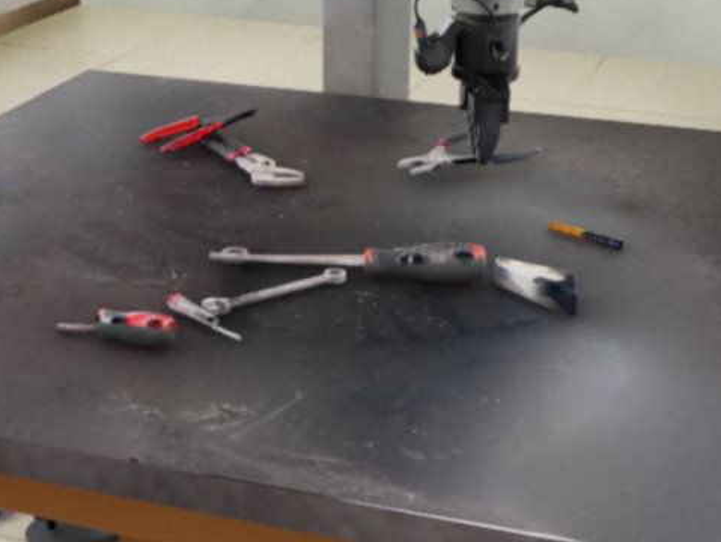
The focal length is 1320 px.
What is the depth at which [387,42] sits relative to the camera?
188.9cm

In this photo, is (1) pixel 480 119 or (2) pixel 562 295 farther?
(1) pixel 480 119

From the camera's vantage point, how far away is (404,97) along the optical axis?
1.97m

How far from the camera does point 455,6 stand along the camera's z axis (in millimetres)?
1389

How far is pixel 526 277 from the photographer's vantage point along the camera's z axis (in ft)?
3.84

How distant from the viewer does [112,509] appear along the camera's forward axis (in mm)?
1027

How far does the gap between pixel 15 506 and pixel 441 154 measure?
2.114ft

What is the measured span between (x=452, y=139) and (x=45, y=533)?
3.392ft

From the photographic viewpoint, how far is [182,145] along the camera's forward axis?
1531 millimetres

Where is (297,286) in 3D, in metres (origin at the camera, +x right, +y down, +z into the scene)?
(-0.057, 0.014, 1.184)

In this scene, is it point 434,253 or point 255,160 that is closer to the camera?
point 434,253

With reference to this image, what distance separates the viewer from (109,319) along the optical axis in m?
1.09

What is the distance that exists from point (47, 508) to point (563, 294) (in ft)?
1.52

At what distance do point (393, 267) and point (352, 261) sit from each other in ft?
0.13

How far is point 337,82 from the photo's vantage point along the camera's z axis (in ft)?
6.32

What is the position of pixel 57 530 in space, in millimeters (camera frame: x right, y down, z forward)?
(-488, 419, 2137)

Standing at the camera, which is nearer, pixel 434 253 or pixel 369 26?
pixel 434 253
